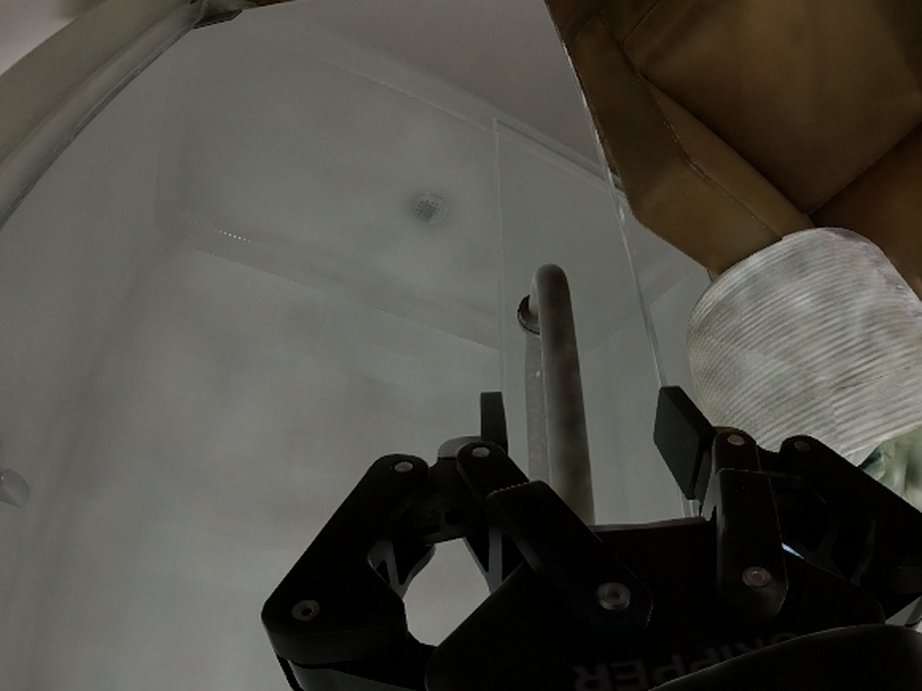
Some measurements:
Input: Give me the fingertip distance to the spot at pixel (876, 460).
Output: Roughly 43.3 cm.
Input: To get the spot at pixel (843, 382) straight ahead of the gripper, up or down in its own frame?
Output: In the gripper's frame, the vertical direction toward the spot at pixel (843, 382) is down.
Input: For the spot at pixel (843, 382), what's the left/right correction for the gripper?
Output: 33.8 cm right to line up with the spot at pixel (843, 382).
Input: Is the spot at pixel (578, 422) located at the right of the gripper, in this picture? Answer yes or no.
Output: Yes.
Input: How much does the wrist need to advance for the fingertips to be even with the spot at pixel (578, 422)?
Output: 5.1 cm along the approach axis.
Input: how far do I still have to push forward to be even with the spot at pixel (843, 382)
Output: Approx. 24.0 cm.
